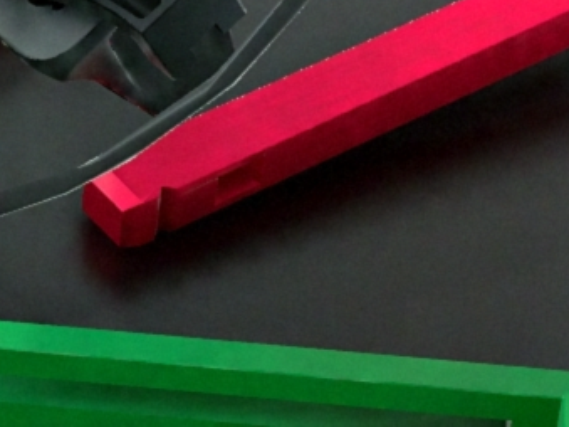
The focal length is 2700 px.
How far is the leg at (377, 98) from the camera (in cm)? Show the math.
True size ≈ 2.2 cm
Endpoints: (355, 47), (391, 129)
Size in pixels = sqrt((391 - 355)^2 + (129 - 47)^2) = 90 px
Distance from the camera = focal length * true size / size in pixels = 2700 * 2.2 / 90 = 66.0 cm
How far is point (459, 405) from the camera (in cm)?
52.1
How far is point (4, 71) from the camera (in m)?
0.682
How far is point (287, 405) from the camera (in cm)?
53.5
